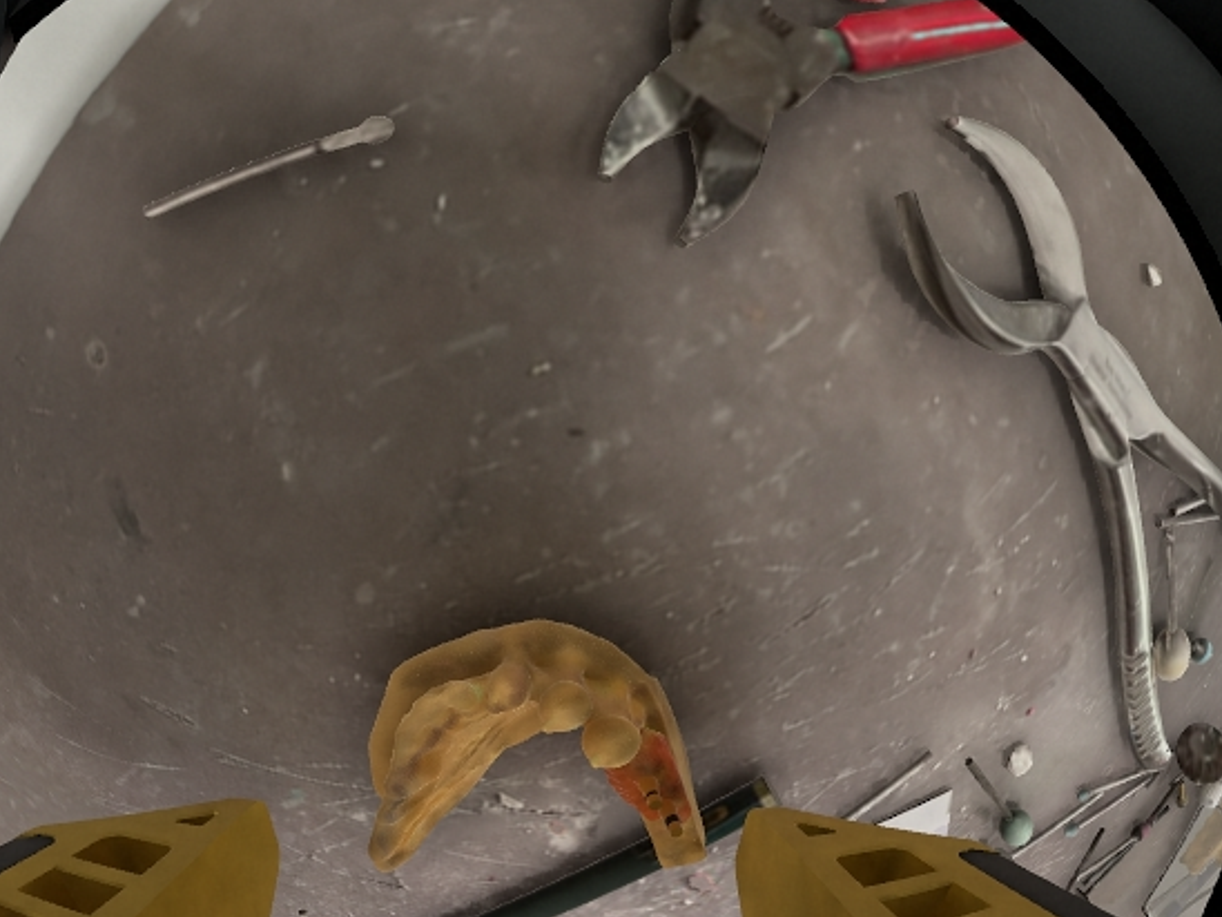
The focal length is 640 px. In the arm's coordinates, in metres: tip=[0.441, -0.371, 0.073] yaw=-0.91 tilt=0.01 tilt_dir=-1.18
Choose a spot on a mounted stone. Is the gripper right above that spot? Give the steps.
Mounted stone: at (1174, 645)
Where the gripper would land: (507, 746)
Offset right in the image ≈ 0.165 m
Offset up in the image ≈ 0.016 m
Image right, in the arm's axes = (cos(yaw), sin(yaw)) = (cos(-0.91), sin(-0.91)) = (0.614, -0.790)
Image up, in the arm's axes = (-sin(yaw), cos(yaw)) = (0.790, 0.614)
Move = offset right × image right + offset up × image up = 0.165 × (0.614, -0.790) + 0.016 × (0.790, 0.614) = (0.114, -0.121) m
Target = tip + move = (0.441, -0.371) + (0.114, -0.121) = (0.555, -0.492) m
Length of the move = √(0.114² + (-0.121)²) = 0.166 m
Lined up (within 0.02 m)? 0.166 ≥ 0.02, so no
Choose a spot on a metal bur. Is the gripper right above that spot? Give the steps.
Metal bur: at (377, 126)
Where the gripper would land: (507, 746)
Offset right in the image ≈ -0.019 m
Offset up in the image ≈ 0.101 m
Image right, in the arm's axes = (cos(yaw), sin(yaw)) = (cos(-0.91), sin(-0.91)) = (0.614, -0.790)
Image up, in the arm's axes = (-sin(yaw), cos(yaw)) = (0.790, 0.614)
Move = offset right × image right + offset up × image up = -0.019 × (0.614, -0.790) + 0.101 × (0.790, 0.614) = (0.068, 0.077) m
Target = tip + move = (0.441, -0.371) + (0.068, 0.077) = (0.509, -0.294) m
Length of the move = √(0.068² + 0.077²) = 0.103 m
Lined up (within 0.02 m)? 0.103 ≥ 0.02, so no
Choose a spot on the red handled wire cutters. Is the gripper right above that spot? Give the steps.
Red handled wire cutters: at (730, 65)
Where the gripper would land: (507, 746)
Offset right in the image ≈ 0.028 m
Offset up in the image ≈ 0.111 m
Image right, in the arm's axes = (cos(yaw), sin(yaw)) = (cos(-0.91), sin(-0.91)) = (0.614, -0.790)
Image up, in the arm's axes = (-sin(yaw), cos(yaw)) = (0.790, 0.614)
Move = offset right × image right + offset up × image up = 0.028 × (0.614, -0.790) + 0.111 × (0.790, 0.614) = (0.105, 0.046) m
Target = tip + move = (0.441, -0.371) + (0.105, 0.046) = (0.546, -0.325) m
Length of the move = √(0.105² + 0.046²) = 0.115 m
Lined up (within 0.02 m)? 0.115 ≥ 0.02, so no
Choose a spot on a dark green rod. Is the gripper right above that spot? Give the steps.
Dark green rod: at (616, 875)
Where the gripper would land: (507, 746)
Offset right in the image ≈ 0.021 m
Offset up in the image ≈ -0.028 m
Image right, in the arm's axes = (cos(yaw), sin(yaw)) = (cos(-0.91), sin(-0.91)) = (0.614, -0.790)
Image up, in the arm's axes = (-sin(yaw), cos(yaw)) = (0.790, 0.614)
Move = offset right × image right + offset up × image up = 0.021 × (0.614, -0.790) + (-0.028) × (0.790, 0.614) = (-0.009, -0.034) m
Target = tip + move = (0.441, -0.371) + (-0.009, -0.034) = (0.432, -0.405) m
Length of the move = √((-0.009)² + (-0.034)²) = 0.035 m
Lined up (within 0.02 m)? 0.035 ≥ 0.02, so no
